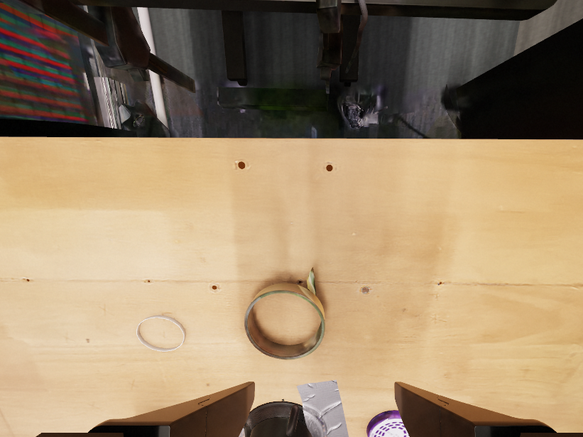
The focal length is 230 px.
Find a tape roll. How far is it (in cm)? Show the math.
Location: (284, 288)
Opposite edges: (247, 338), (322, 306)
Size in pixels = sqrt((322 - 247)^2 + (338 - 306)^2) = 82 px
Real size ≈ 8.3 cm
Depth = focal length * real size / size in pixels = 230 * 8.3 / 82 = 23.3 cm
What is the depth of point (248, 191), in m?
0.22
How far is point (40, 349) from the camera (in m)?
0.27
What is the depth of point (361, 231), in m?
0.23
